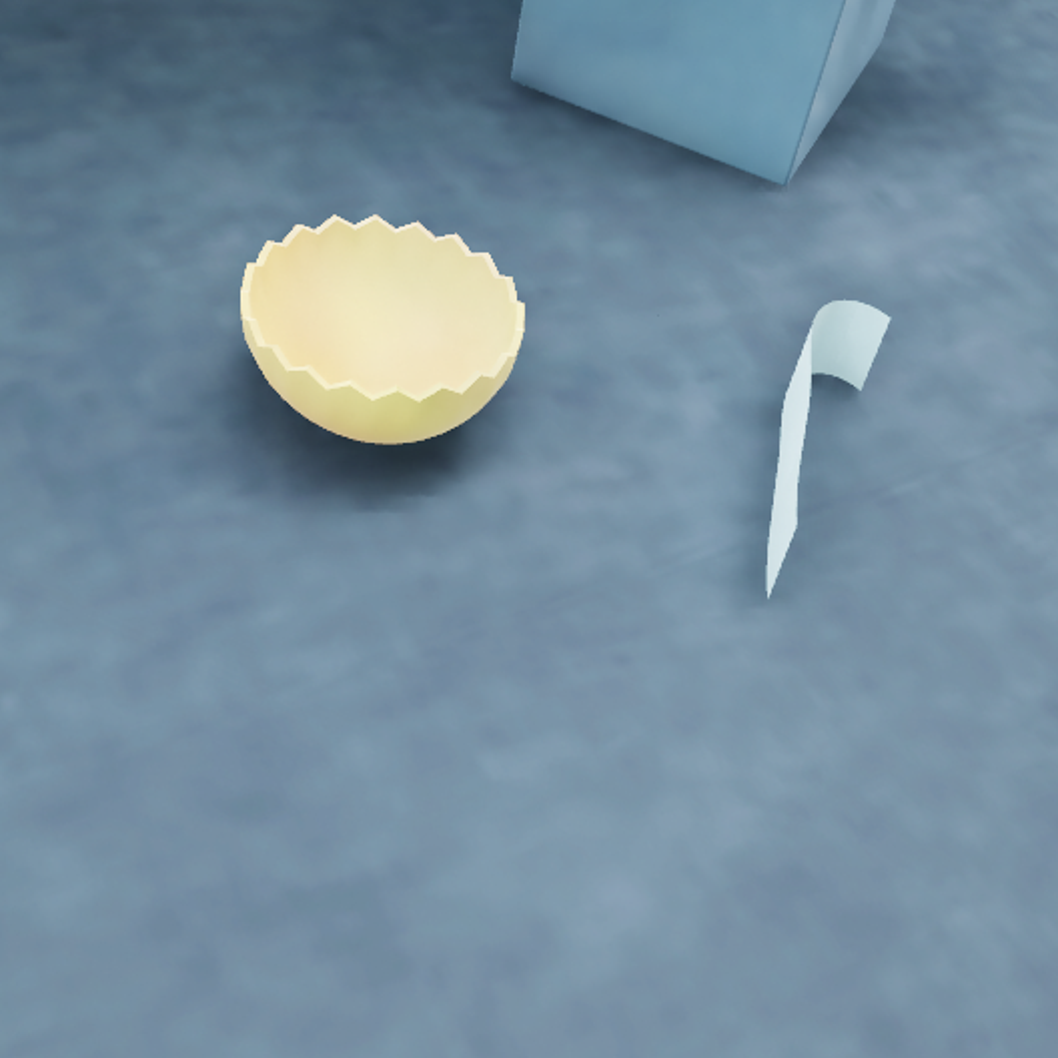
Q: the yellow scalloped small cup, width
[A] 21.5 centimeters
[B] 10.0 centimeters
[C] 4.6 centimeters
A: C
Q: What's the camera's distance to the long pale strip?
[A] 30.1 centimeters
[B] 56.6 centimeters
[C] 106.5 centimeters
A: A
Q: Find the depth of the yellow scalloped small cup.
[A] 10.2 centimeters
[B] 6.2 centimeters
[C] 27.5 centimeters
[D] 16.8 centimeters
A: C
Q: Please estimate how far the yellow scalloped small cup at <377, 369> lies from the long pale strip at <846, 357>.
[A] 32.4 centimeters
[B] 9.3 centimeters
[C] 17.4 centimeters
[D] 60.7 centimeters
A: B
